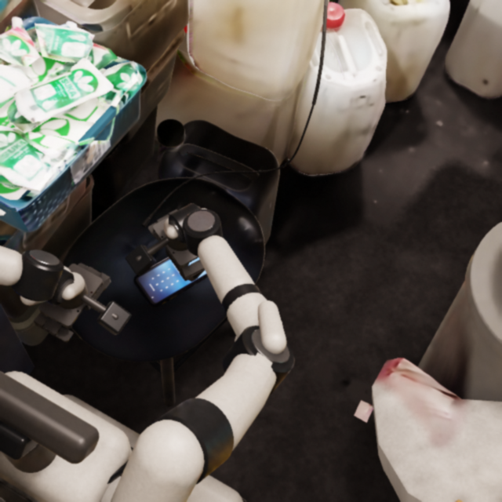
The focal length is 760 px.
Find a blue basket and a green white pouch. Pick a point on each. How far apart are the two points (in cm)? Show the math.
Blue basket: pixel (36, 207), depth ≈ 122.1 cm
Green white pouch: pixel (65, 49), depth ≈ 129.1 cm
Gap across the image ≈ 27.4 cm
Depth gap = 129.1 - 122.1 = 7.0 cm
Distance = sqrt(gap across the image^2 + depth gap^2) = sqrt(27.4^2 + 7.0^2) = 28.3 cm
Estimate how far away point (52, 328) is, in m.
1.294
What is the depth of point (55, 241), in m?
1.605
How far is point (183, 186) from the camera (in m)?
1.670
